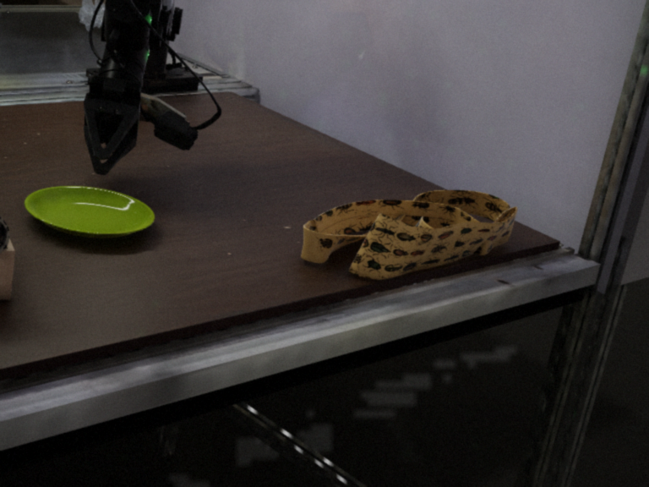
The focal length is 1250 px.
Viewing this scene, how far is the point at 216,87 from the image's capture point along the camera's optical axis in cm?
216.9

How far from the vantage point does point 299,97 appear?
7.056 feet

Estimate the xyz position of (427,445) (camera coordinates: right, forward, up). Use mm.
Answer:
(222, 2695, -436)

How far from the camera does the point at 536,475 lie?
6.107ft

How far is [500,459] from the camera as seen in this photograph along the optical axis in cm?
269.5

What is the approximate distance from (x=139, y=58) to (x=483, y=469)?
1.371 metres

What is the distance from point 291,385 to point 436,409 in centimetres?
154.9

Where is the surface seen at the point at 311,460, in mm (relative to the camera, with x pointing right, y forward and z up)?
(-23, 2203, -383)

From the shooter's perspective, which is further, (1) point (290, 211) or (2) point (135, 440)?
(2) point (135, 440)

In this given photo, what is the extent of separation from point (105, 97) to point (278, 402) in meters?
1.315

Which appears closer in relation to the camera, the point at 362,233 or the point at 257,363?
the point at 257,363

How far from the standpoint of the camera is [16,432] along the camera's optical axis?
1.082 meters

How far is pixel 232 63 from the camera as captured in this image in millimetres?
2257

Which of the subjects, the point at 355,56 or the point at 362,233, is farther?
the point at 355,56

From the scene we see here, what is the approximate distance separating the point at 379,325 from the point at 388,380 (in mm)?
1561

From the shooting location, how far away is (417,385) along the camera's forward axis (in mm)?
2958

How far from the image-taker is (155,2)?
5.489 ft
